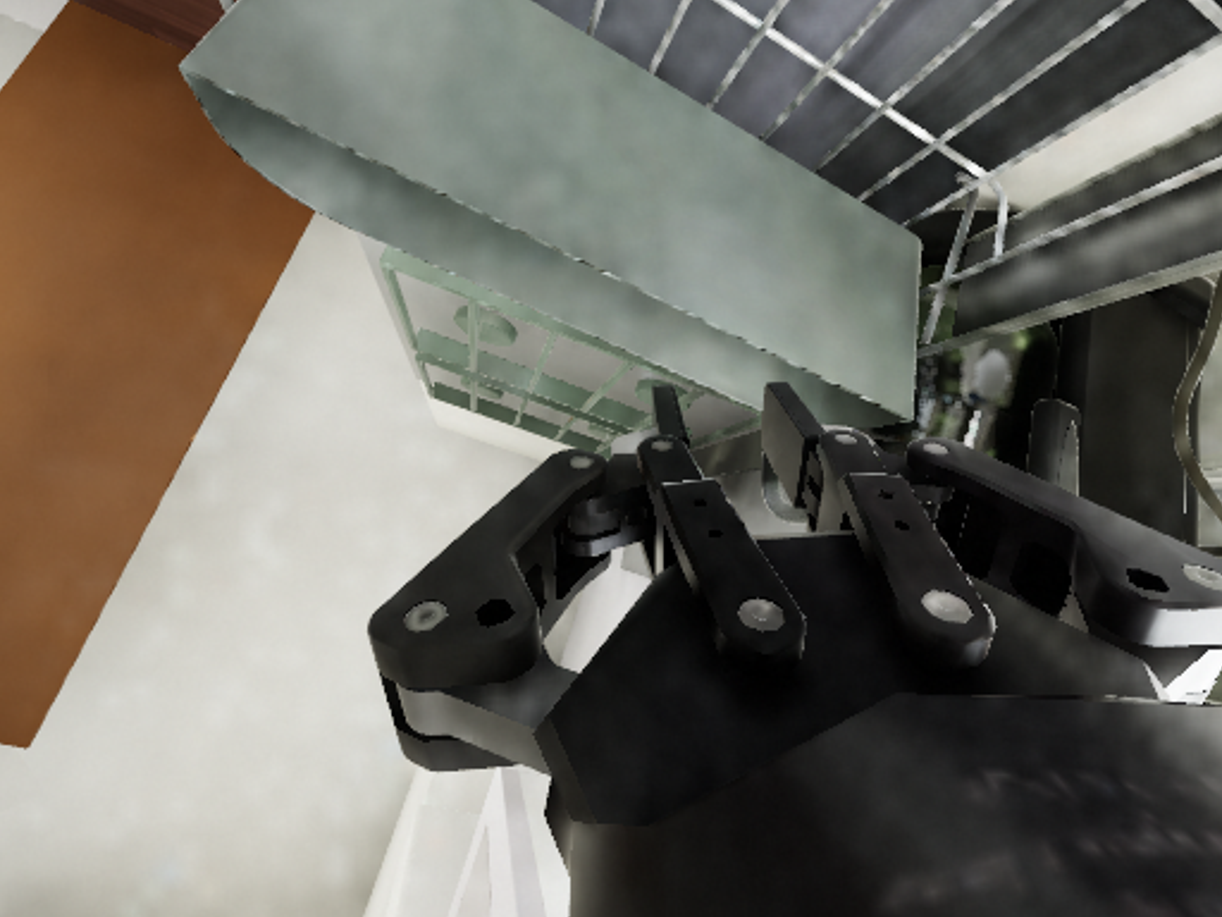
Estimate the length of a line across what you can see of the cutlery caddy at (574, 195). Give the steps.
Real size ≈ 11.8 cm
Endpoints: (511, 300), (648, 74)
Size in pixels = √((648 − 511)² + (300 − 74)²) = 264 px
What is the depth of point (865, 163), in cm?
29.6
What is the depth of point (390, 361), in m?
1.891
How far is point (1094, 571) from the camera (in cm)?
9.0
